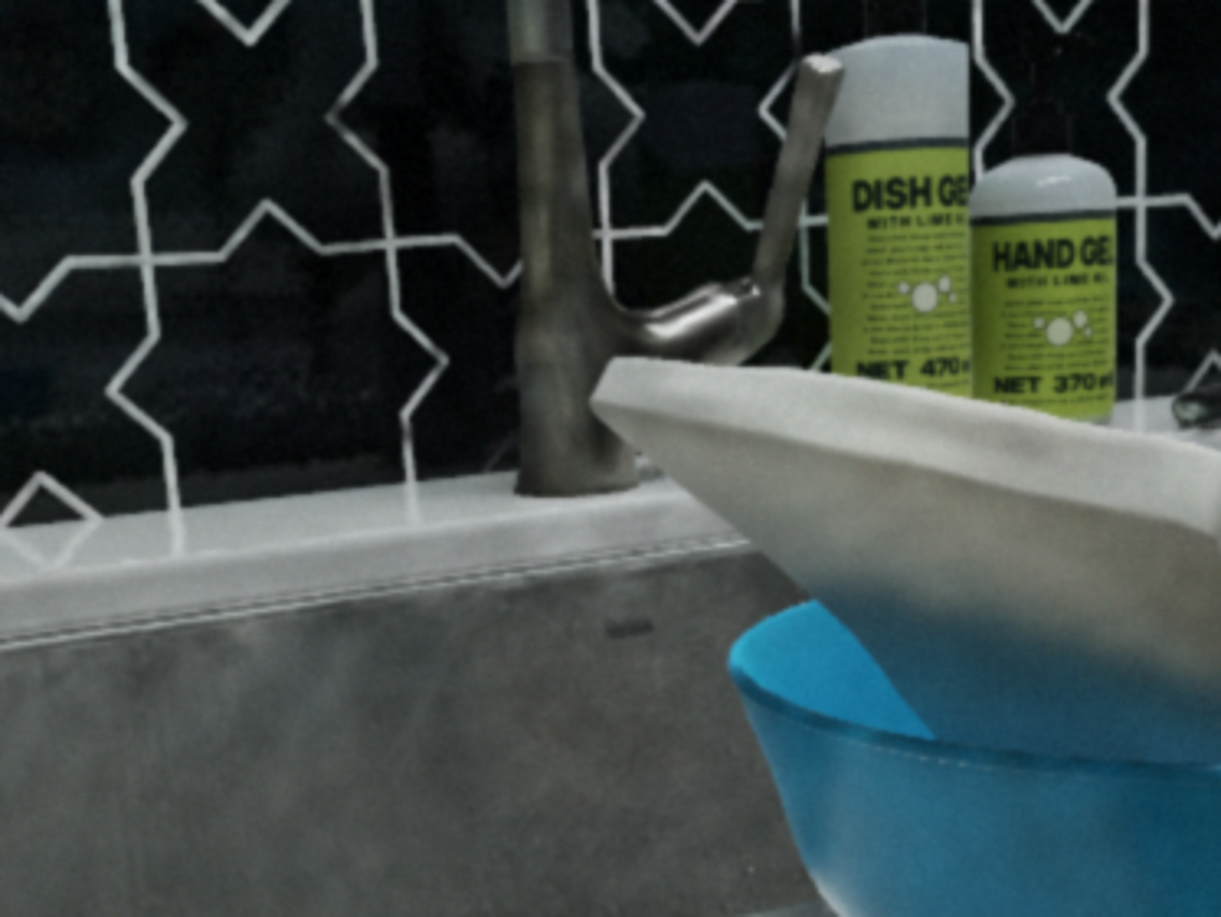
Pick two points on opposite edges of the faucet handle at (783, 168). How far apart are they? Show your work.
Real span ≈ 10.7 cm
Edges: (746, 316), (812, 56)
Span in pixels = √((812 − 746)² + (316 − 56)²) = 268 px
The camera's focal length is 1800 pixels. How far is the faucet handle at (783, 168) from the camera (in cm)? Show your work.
Depth = focal length × real span / span in pixels = 1800 × 10.7 / 268 = 71.9 cm
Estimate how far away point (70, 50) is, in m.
0.72
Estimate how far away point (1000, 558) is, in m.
0.18
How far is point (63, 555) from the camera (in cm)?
65.8
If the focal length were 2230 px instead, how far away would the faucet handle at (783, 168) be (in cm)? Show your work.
Depth = focal length × real span / span in pixels = 2230 × 10.7 / 268 = 89.0 cm
